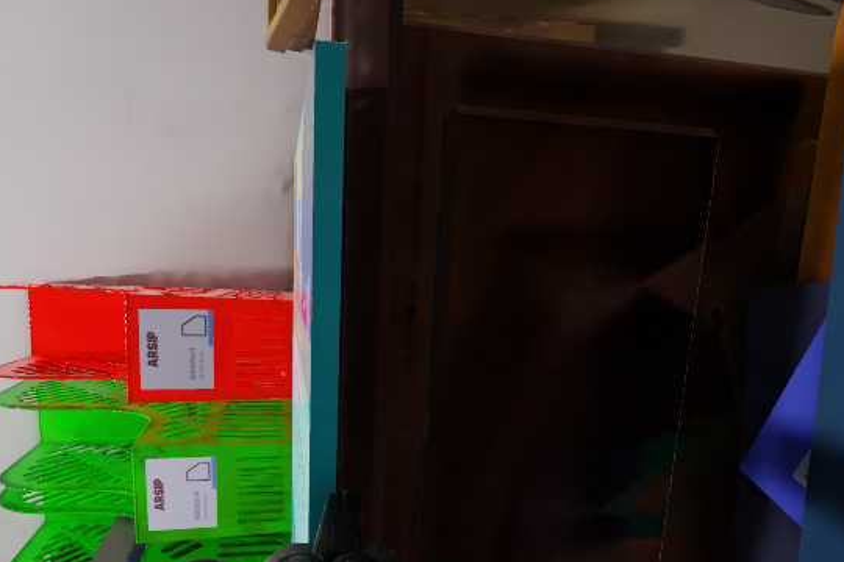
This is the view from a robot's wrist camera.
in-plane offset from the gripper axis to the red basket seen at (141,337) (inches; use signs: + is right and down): (-6.7, -1.0)
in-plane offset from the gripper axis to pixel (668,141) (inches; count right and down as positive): (+5.5, -5.2)
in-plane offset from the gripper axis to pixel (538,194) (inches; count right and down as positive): (+3.1, -4.2)
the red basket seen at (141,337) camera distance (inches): 15.4
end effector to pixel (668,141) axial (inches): 4.1
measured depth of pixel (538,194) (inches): 9.2
